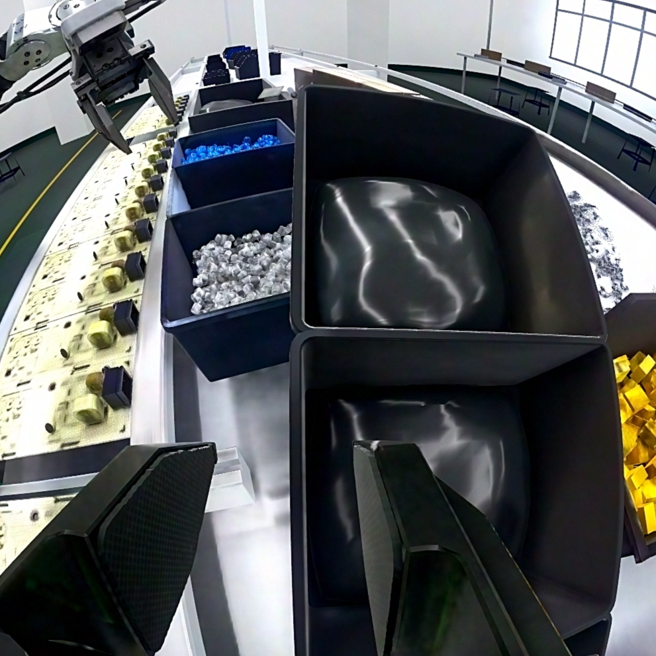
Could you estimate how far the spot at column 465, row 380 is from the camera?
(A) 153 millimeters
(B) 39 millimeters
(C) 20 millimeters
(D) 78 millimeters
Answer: A
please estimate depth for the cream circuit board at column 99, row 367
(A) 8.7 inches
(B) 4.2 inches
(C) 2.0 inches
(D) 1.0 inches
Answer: A
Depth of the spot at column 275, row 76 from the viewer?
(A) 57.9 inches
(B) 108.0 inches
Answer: A
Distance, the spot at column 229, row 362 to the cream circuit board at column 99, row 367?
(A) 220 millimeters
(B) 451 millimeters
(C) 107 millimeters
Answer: C
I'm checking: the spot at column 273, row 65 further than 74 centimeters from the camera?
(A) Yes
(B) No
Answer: A
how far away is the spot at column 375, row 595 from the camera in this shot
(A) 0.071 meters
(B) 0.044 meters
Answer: B
